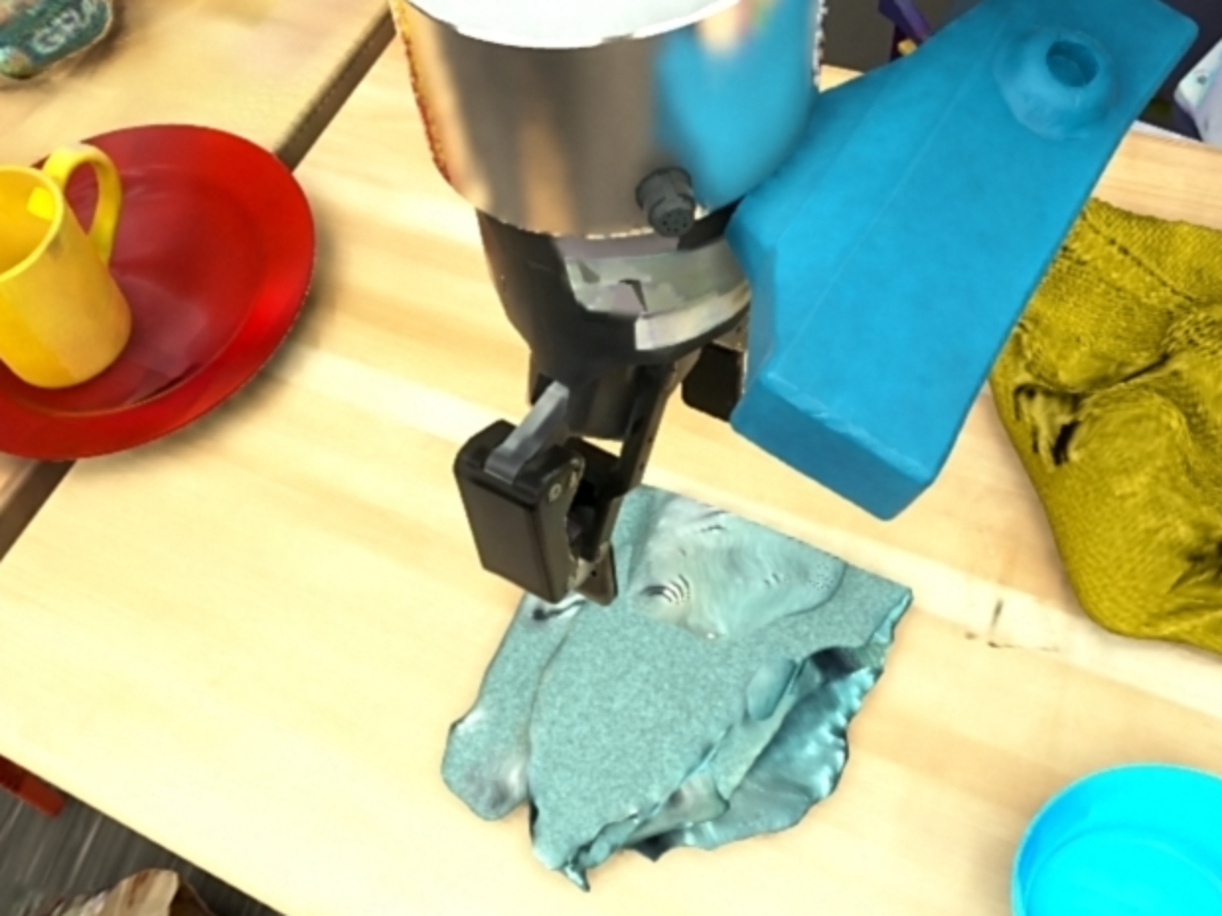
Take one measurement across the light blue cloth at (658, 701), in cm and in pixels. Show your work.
Actual span ~ 17.4 cm
Edges: (503, 634), (839, 779)
Apparent span = sqrt((839 - 503)**2 + (779 - 634)**2) = 366 px
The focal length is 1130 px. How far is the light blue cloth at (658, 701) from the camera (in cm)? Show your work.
Depth = focal length * actual span / apparent span = 1130 * 17.4 / 366 = 53.7 cm
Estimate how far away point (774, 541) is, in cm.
56.0
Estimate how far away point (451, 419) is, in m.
0.645
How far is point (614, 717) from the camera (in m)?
0.533
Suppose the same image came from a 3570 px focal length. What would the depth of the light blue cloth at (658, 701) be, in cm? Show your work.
Depth = focal length * actual span / apparent span = 3570 * 17.4 / 366 = 169.7 cm
